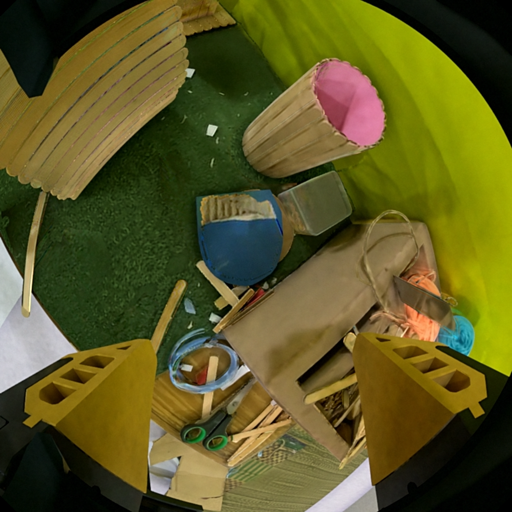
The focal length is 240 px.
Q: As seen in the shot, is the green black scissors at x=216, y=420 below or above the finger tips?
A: below
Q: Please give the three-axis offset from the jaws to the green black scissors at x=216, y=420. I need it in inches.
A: left 1.6, down 6.9, forward 2.2
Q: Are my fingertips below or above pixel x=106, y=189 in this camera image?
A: below
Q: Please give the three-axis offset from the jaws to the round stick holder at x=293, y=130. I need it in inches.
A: right 1.0, up 3.5, forward 3.3
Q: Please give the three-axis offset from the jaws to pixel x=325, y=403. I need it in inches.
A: right 2.3, down 4.1, forward 1.2
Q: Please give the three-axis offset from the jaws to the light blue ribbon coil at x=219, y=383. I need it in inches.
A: left 1.4, down 5.2, forward 3.0
